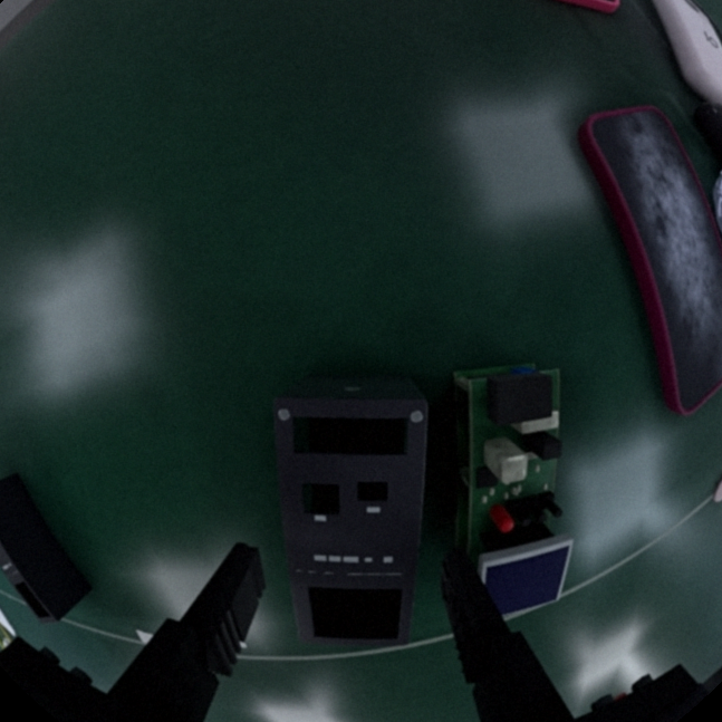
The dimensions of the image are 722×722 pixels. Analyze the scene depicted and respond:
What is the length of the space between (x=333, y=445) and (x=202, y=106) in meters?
0.168

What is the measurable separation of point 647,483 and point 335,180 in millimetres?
218

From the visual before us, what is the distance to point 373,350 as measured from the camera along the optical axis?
128 mm

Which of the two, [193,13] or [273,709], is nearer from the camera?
[193,13]

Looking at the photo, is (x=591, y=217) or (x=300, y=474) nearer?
(x=300, y=474)

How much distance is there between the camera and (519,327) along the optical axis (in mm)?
126

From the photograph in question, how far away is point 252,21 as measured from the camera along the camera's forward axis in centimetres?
11.2

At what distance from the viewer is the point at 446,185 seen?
0.121 m

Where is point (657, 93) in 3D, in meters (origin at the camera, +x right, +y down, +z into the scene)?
(0.190, -0.165, 0.107)

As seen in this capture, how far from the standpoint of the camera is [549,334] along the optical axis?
0.125 m

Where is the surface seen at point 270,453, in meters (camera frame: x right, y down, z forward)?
(-0.037, 0.038, 0.133)

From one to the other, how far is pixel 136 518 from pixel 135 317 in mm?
105

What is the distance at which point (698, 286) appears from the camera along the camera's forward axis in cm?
11.0

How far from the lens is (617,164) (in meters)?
0.106

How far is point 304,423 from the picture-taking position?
12.0 cm

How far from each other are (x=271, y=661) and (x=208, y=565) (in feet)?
0.277

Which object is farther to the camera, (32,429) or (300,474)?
(32,429)
